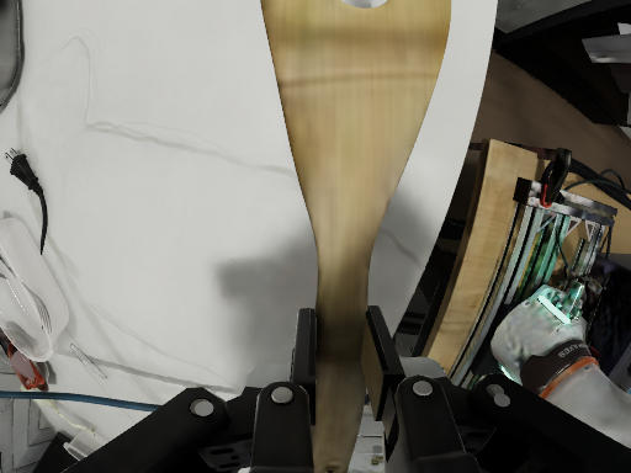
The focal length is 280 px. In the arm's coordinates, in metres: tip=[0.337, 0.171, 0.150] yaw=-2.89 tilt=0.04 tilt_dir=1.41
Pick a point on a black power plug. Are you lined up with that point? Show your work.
Black power plug: pixel (30, 181)
Spot straight below the gripper: (330, 242)
Error right in the image ≈ -0.271 m
Error up in the image ≈ 0.061 m
Image right, in the arm's axes = (cos(yaw), sin(yaw)) = (cos(-2.89), sin(-2.89)) = (-0.969, -0.249)
Image up, in the arm's axes = (-sin(yaw), cos(yaw)) = (0.249, -0.969)
Move = error right × image right + error up × image up = -0.271 × (-0.969, -0.249) + 0.061 × (0.249, -0.969) = (0.278, 0.008) m
Target = tip + move = (0.337, 0.171) + (0.278, 0.008) = (0.615, 0.179) m
Length of the move = √(0.278² + 0.008²) = 0.278 m
Lined up (within 0.02 m)? 0.278 ≥ 0.02, so no
